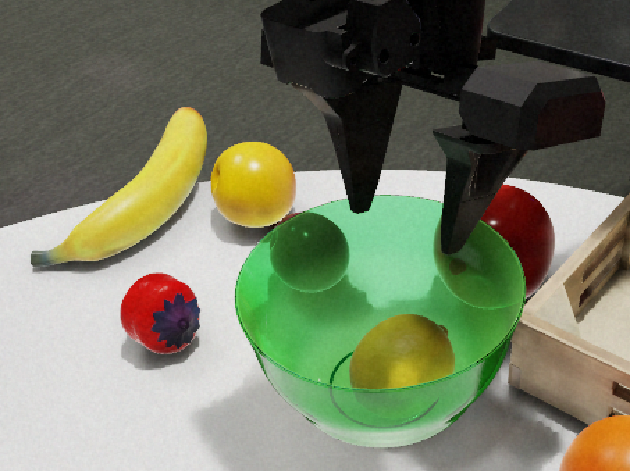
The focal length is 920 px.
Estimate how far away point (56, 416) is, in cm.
52.0
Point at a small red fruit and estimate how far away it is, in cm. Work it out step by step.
Pixel: (162, 317)
Opposite edges: (126, 292), (195, 333)
Apparent size = sqrt((195 - 126)**2 + (333 - 292)**2) = 80 px
Physical size ~ 4.7 cm
Distance = focal length * physical size / apparent size = 920 * 4.7 / 80 = 54.0 cm
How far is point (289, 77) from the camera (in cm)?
40.8
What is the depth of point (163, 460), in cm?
49.7
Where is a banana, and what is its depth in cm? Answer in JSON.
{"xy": [109, 231], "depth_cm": 61.0}
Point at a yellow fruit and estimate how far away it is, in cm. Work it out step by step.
Pixel: (257, 177)
Opposite edges: (210, 184), (296, 184)
Apparent size = 296 - 210 = 86 px
Physical size ~ 6.0 cm
Distance = focal length * physical size / apparent size = 920 * 6.0 / 86 = 64.2 cm
